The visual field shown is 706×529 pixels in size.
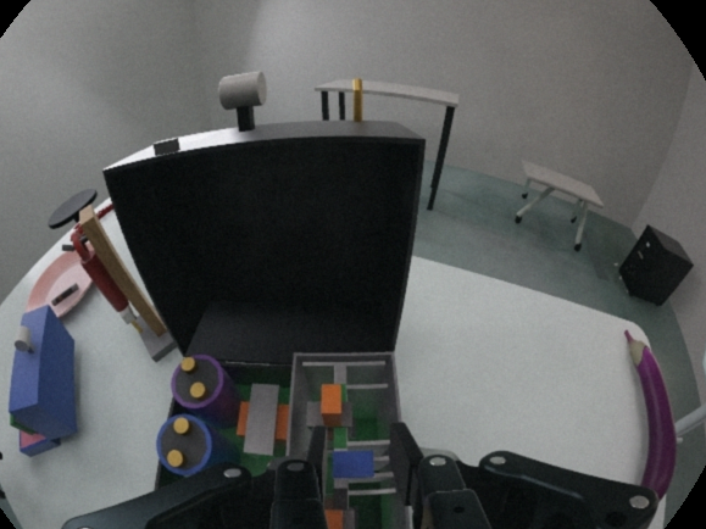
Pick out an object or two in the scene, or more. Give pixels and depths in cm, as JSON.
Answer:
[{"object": "tool stand", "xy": [161, 340], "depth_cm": 25.9}, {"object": "furniture", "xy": [533, 173], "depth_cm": 135.8}, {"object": "side table", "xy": [427, 98], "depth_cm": 131.5}, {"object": "purple eggplant", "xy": [644, 369], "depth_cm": 20.9}]

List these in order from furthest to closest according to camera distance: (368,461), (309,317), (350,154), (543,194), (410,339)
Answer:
1. (543,194)
2. (410,339)
3. (309,317)
4. (350,154)
5. (368,461)

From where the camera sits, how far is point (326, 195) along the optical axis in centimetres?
21.1

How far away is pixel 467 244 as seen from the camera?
5.140ft

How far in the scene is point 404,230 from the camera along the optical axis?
6.46 inches

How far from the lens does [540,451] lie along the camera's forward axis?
0.19 metres

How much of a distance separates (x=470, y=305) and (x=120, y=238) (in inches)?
23.54

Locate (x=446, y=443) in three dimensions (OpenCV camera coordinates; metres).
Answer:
(0.086, 0.158, 0.210)

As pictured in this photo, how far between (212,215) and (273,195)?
5.7 cm

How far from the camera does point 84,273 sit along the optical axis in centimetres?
33.7

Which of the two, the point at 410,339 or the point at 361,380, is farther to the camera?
the point at 410,339

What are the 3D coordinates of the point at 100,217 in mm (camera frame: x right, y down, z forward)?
(-567, -112, 458)

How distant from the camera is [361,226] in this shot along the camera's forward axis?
0.23 m

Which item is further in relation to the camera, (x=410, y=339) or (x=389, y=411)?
(x=410, y=339)

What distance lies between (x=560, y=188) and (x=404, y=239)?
166.4 centimetres

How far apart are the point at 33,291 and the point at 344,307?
566 millimetres

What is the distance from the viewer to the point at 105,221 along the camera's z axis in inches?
17.98

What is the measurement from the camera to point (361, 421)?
0.22 meters
